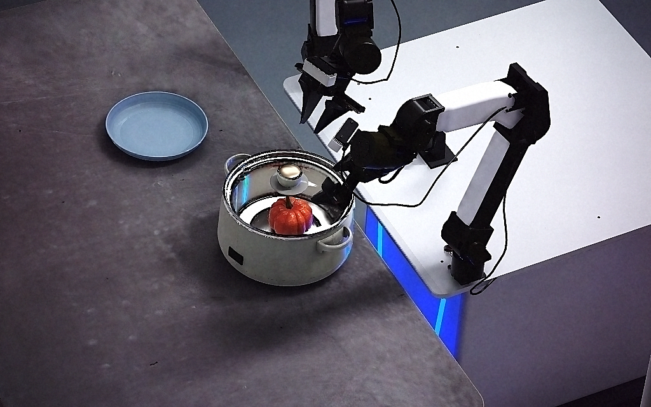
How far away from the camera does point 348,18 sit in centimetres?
454.2

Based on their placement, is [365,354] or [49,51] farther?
[49,51]

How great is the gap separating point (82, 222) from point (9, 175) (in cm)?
19.0

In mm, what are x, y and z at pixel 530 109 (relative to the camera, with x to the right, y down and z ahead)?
(356, -163, 4320)

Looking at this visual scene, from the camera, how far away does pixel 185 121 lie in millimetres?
4845

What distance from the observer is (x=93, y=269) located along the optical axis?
452.8 cm

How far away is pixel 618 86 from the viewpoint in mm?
4972

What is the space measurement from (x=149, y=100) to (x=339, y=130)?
0.740 meters

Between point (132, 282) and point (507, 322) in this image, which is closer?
point (132, 282)

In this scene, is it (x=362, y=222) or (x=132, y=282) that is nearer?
(x=132, y=282)

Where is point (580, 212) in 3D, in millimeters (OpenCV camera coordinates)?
(481, 16, 4699)

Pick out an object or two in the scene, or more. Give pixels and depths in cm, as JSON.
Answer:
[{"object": "cooking pot", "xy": [256, 258], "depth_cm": 446.2}, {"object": "blue plate", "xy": [165, 135], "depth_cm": 481.1}]

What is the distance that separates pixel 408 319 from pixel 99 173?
683 mm

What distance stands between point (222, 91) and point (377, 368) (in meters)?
0.806

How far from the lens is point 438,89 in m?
4.949

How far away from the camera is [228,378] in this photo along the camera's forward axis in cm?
434.3

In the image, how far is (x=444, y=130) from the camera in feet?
13.930

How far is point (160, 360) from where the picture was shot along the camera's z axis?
4.365 metres
